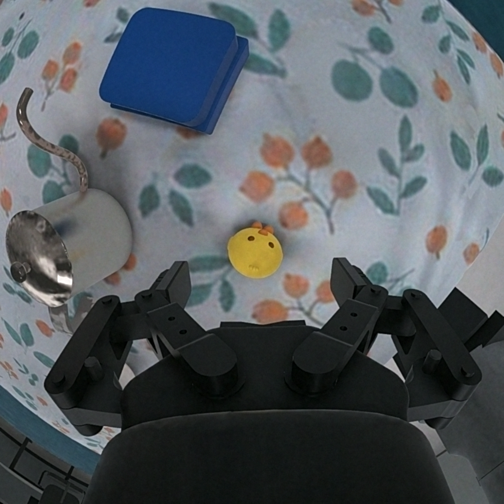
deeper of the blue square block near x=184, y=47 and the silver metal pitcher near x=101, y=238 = silver metal pitcher
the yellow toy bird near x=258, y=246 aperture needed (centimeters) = 3.4
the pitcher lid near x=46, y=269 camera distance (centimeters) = 11.4
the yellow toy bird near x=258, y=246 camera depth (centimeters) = 15.7
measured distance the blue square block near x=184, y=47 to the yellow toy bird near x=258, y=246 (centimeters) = 12.4
